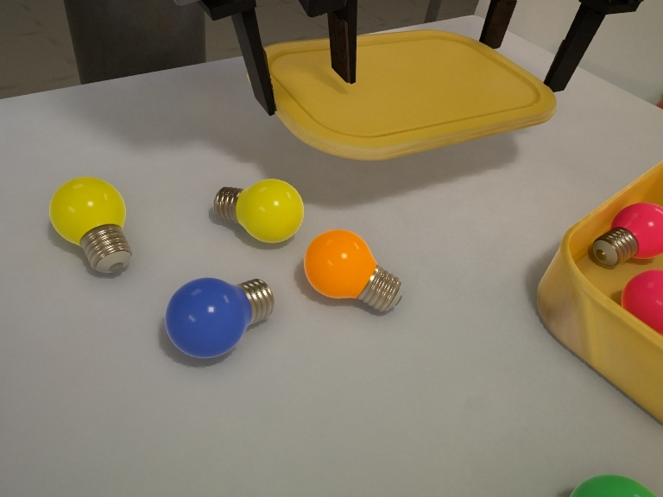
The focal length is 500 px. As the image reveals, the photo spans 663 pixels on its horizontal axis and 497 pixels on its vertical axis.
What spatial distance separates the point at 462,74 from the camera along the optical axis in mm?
433

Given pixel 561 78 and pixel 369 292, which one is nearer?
pixel 369 292

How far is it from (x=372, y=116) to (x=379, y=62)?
9.2cm

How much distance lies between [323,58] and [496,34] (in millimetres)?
187

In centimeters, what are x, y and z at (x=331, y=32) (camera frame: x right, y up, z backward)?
(0.0, 15.1, -35.2)

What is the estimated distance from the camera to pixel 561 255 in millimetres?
319

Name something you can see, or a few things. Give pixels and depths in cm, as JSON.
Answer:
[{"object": "yellow box lid", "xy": [407, 97], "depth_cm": 38.8}, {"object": "yellow light bulb", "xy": [85, 199], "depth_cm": 29.9}, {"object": "pink light bulb", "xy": [639, 223], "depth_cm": 37.4}, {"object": "blue light bulb", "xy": [191, 327], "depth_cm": 25.4}, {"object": "orange light bulb", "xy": [343, 271], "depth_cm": 29.8}]

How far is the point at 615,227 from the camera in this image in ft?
1.266

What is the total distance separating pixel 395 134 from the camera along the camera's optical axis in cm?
34.3

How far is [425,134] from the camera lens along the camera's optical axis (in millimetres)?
348

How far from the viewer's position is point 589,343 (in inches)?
12.19

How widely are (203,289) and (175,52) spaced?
42.4cm

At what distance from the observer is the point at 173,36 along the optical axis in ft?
1.875

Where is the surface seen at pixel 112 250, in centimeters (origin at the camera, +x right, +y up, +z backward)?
(-12.9, -0.1, -29.8)

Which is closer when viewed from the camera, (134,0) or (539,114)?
(539,114)

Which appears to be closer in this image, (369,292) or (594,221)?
(369,292)

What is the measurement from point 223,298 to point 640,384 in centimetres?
24.4

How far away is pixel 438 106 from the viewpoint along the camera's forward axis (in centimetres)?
38.5
